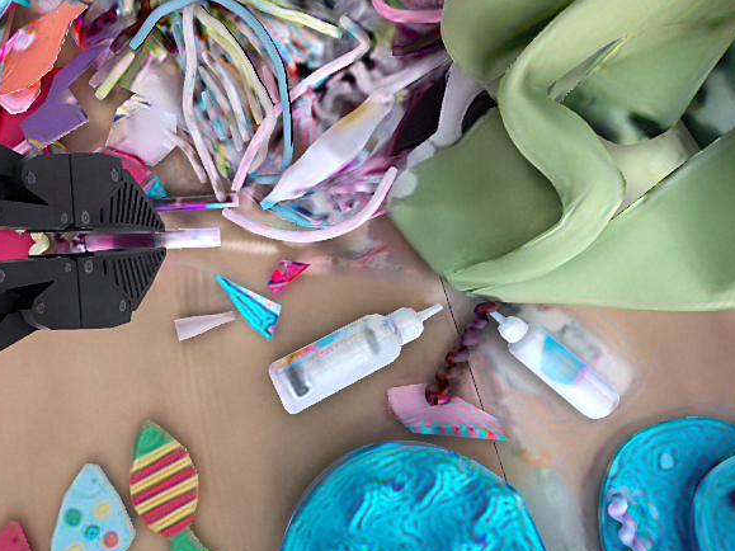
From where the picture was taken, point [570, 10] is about 6.0 in away.
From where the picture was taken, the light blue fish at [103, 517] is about 7.7 in away.
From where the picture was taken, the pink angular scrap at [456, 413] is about 10.5 in away.
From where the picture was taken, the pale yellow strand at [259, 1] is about 9.4 in away.
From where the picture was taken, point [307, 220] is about 10.1 in away.
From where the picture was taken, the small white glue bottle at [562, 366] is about 10.6 in away.
